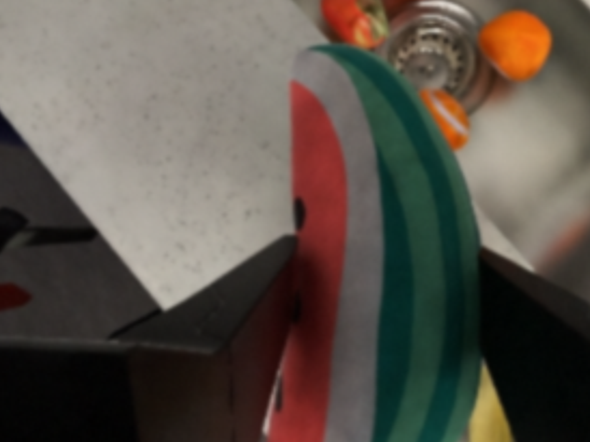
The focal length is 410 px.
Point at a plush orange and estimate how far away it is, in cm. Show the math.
Location: (528, 42)
Endpoints: (493, 19), (540, 66)
Span in the image = sqrt((540 - 493)^2 + (66 - 19)^2) = 66 px
True span ≈ 5.4 cm
Depth = focal length * true span / span in the image = 410 * 5.4 / 66 = 33.5 cm
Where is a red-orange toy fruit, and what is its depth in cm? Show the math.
Location: (364, 24)
Endpoints: (331, 28), (381, 3)
Span in the image = sqrt((381 - 331)^2 + (28 - 3)^2) = 56 px
True span ≈ 4.7 cm
Depth = focal length * true span / span in the image = 410 * 4.7 / 56 = 34.4 cm
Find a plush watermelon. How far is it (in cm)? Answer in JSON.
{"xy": [384, 244], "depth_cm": 8.4}
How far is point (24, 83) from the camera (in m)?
0.21
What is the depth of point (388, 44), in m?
0.39
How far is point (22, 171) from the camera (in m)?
1.05
